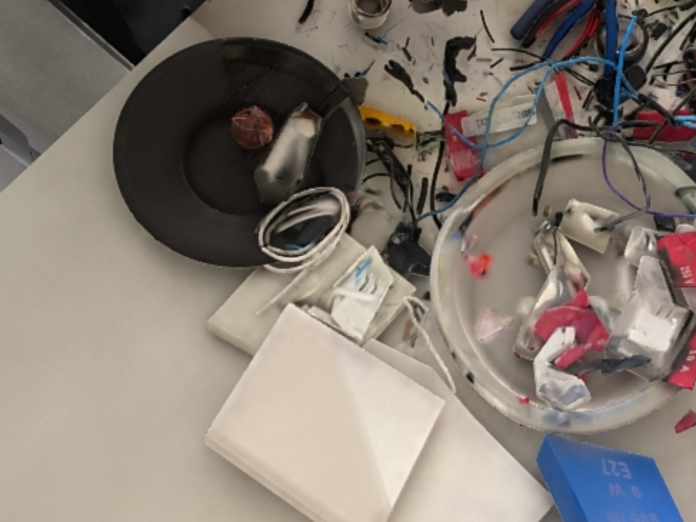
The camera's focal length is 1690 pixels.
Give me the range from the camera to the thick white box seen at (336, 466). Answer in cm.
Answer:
Approx. 152 cm
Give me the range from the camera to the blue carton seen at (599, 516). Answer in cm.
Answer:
Approx. 150 cm
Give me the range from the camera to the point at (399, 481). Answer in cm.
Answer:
Approx. 152 cm
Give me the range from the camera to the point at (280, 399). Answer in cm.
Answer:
Approx. 154 cm
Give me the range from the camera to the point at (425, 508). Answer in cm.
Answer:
Approx. 155 cm
